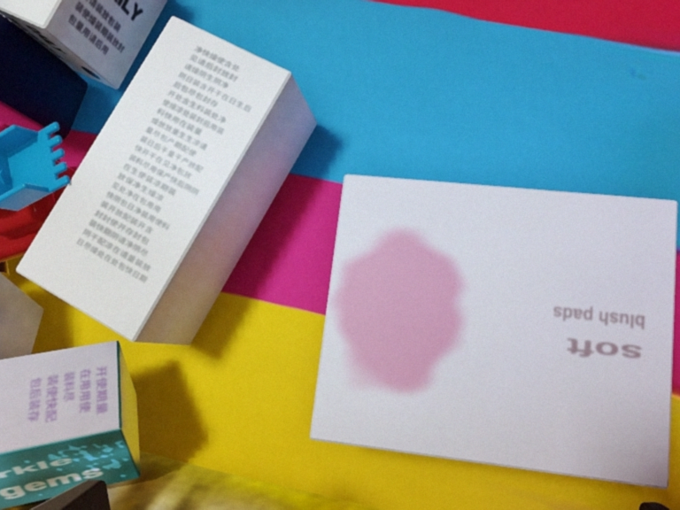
distance from camera to the long white box seen at x=177, y=130? A rough figure will do. Tell me briefly.
Estimated at 17 cm.
Work out how far the spot at pixel x=235, y=85 is from the camera's viewpoint. A rough figure will do. Tell me briefly.
Maybe 17 cm.
What depth would a depth sensor at the camera report for the spot at pixel x=74, y=32? A rough figure will do. Tell me briefly.
19 cm or so.
Which is closer to the camera if you compare the spot at pixel x=488, y=204 and the spot at pixel x=269, y=202? Answer in a sentence.
The closer one is the spot at pixel x=488, y=204.
